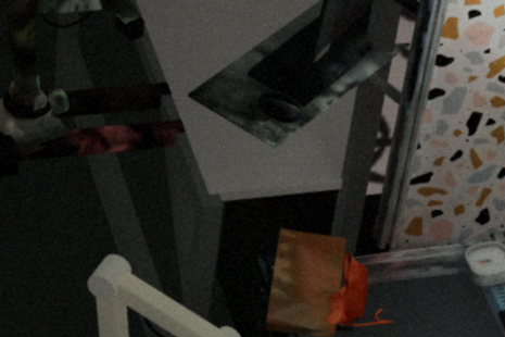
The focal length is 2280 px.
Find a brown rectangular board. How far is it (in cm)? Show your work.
Pixel: (293, 284)
Endpoints: (272, 279), (339, 289)
Apparent size = sqrt((339 - 272)^2 + (289 - 279)^2) = 68 px
Actual size ≈ 13.4 cm
Distance = focal length * actual size / apparent size = 2280 * 13.4 / 68 = 449.3 cm
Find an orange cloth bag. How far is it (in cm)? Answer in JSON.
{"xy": [354, 273], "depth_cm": 454.8}
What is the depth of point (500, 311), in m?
4.536
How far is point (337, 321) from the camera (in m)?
4.419
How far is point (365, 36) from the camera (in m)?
4.498
